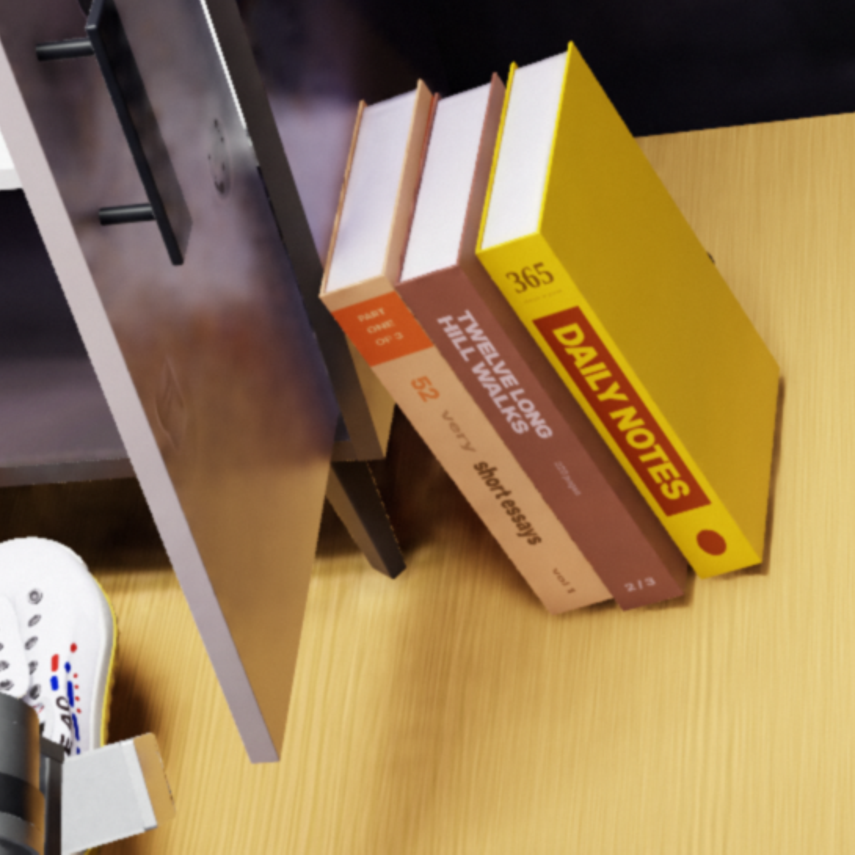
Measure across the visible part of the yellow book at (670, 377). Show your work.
Real size ≈ 27.9 cm
Opposite edges: (502, 113), (765, 526)
Apparent size = √((765 − 502)² + (526 − 113)²) = 490 px
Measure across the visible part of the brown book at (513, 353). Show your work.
Real size ≈ 26.7 cm
Opposite edges: (427, 128), (601, 580)
Apparent size = √((601 − 427)² + (580 − 128)²) = 484 px
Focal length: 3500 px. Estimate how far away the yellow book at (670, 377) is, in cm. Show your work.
Depth = focal length × real size ÷ apparent size = 3500 × 27.9 ÷ 490 = 199.3 cm
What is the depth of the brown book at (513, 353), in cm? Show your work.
Depth = focal length × real size ÷ apparent size = 3500 × 26.7 ÷ 484 = 193.1 cm
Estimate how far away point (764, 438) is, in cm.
200.2
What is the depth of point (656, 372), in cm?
188.1
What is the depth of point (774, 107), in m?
2.384
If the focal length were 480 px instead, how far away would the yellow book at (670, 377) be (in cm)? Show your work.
Depth = focal length × real size ÷ apparent size = 480 × 27.9 ÷ 490 = 27.3 cm
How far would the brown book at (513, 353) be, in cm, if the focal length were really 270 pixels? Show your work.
Depth = focal length × real size ÷ apparent size = 270 × 26.7 ÷ 484 = 14.9 cm
